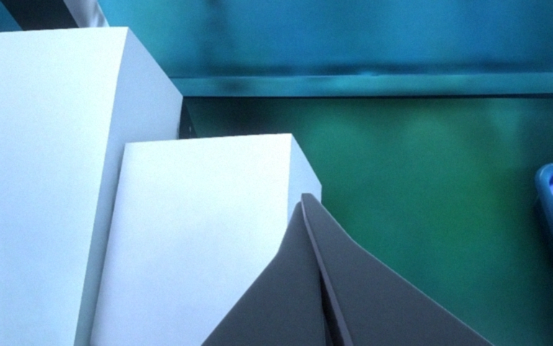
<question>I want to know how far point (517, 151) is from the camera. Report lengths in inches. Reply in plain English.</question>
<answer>Looks like 21.3 inches.</answer>
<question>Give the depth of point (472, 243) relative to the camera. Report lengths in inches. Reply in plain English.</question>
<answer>I'd say 19.4 inches.</answer>
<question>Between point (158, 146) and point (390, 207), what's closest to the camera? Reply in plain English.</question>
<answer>Point (158, 146) is nearer.</answer>
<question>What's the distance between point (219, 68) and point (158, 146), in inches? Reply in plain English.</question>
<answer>I get 15.5 inches.</answer>
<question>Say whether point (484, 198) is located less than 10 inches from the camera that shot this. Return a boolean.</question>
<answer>False</answer>
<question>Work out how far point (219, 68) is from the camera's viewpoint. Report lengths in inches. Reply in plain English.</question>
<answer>22.6 inches from the camera.</answer>
